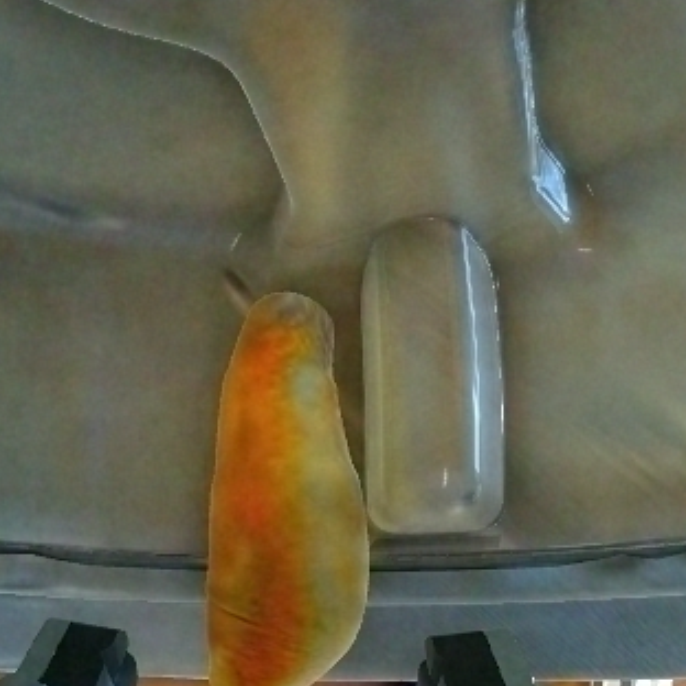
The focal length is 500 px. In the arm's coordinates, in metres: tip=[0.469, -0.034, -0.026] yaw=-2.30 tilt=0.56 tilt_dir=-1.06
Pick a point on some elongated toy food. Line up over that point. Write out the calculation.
Elongated toy food: pixel (273, 500)
Where the gripper would land: (257, 619)
Error right in the picture ≈ 0.000 m
Error up in the picture ≈ 0.030 m
Picture right, in the arm's axes = (cos(yaw), sin(yaw)) = (cos(-2.30), sin(-2.30)) = (-0.666, -0.746)
Picture up, in the arm's axes = (-sin(yaw), cos(yaw)) = (0.746, -0.666)
Move = error right × picture right + error up × picture up = 0.000 × (-0.666, -0.746) + 0.030 × (0.746, -0.666) = (0.022, -0.020) m
Goal = tip + move = (0.469, -0.034) + (0.022, -0.020) = (0.491, -0.054) m
Length of the move = √(0.022² + (-0.020)²) = 0.030 m
Lined up already (within 0.02 m)? 0.030 ≥ 0.02, so no
